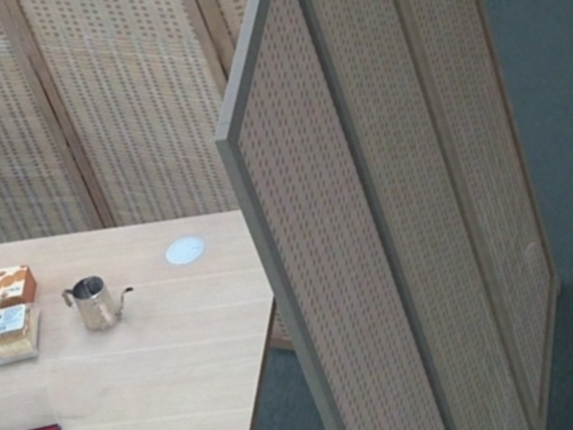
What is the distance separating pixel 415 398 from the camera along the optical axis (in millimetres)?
3671

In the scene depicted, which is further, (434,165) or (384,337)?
(434,165)

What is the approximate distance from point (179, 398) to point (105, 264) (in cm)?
45.0

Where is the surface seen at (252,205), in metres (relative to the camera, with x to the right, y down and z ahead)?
(-0.044, -0.012, 2.907)

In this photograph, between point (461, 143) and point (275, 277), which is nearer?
point (275, 277)

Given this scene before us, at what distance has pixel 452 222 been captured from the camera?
413.9cm

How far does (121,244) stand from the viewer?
439.1 centimetres

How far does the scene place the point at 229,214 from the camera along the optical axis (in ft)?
14.327

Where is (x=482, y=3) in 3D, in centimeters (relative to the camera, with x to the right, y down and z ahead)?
(39.5, -42.5, 453.1)

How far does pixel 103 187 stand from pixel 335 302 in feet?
5.945

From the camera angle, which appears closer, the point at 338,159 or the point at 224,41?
the point at 338,159

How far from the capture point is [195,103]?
15.302 ft

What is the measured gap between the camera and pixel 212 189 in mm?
4834

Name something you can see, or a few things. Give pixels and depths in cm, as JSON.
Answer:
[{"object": "silver metal pouring pot", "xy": [94, 316], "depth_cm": 418.6}, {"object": "packaged cake", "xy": [12, 331], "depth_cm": 420.4}, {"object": "pale blue round disc", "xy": [184, 247], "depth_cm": 432.5}]

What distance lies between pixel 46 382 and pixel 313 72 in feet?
3.557

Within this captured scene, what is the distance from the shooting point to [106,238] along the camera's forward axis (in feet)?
14.497

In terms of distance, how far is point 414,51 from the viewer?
13.088ft

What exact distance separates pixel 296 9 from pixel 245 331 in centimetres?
97.0
